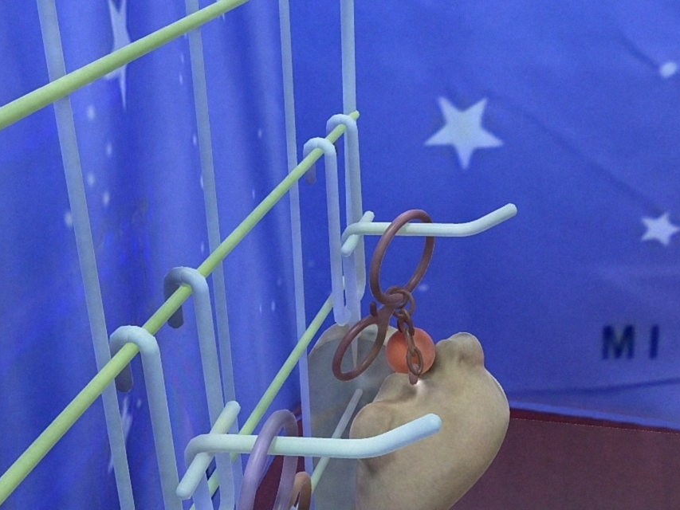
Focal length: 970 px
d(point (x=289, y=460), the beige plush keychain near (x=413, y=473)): 95 millimetres
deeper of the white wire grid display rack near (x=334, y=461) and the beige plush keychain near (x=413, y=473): The white wire grid display rack
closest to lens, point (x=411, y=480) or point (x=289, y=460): Point (x=289, y=460)
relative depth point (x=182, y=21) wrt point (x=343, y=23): -104 millimetres
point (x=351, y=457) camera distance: 180 millimetres
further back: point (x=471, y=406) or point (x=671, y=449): Point (x=671, y=449)
